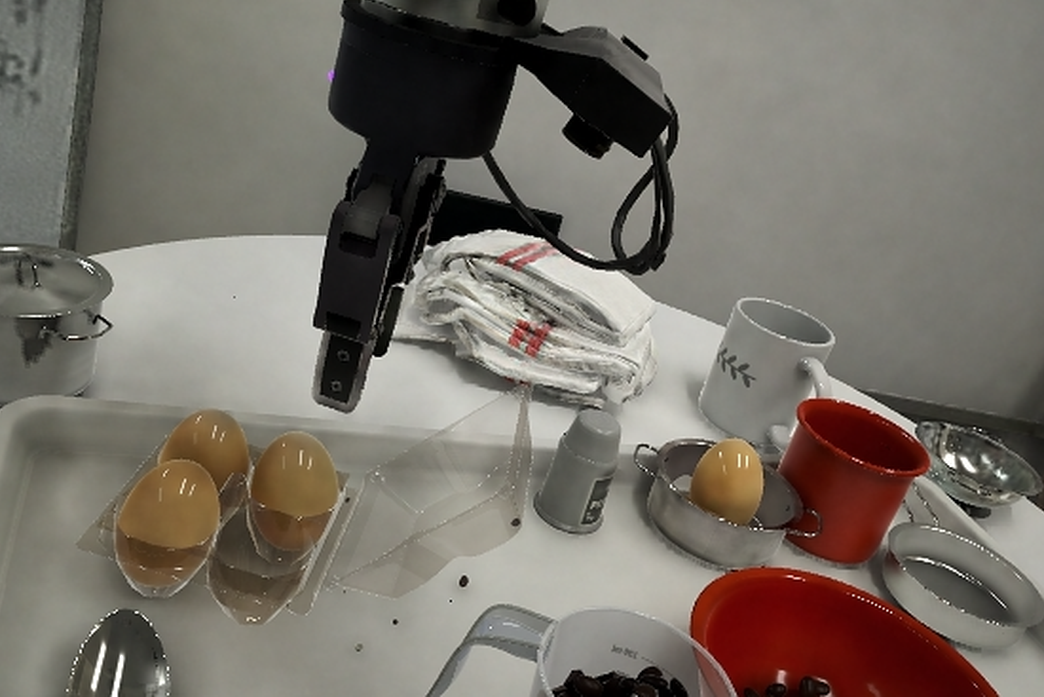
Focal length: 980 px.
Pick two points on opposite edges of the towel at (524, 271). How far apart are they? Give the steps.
Real span: about 18.8 cm
Endpoints: (450, 240), (646, 322)
Span in the image = sqrt((646 - 450)^2 + (322 - 240)^2) = 212 px
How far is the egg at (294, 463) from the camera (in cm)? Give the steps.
Real span: about 4.3 cm
Endpoints: (294, 431), (294, 516)
Span in the image = 516 - 431 = 85 px
Depth = focal length * real span / span in the image = 980 * 4.3 / 85 = 49.6 cm
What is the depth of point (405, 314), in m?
0.829
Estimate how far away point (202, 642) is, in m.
0.457
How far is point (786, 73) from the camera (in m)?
1.186
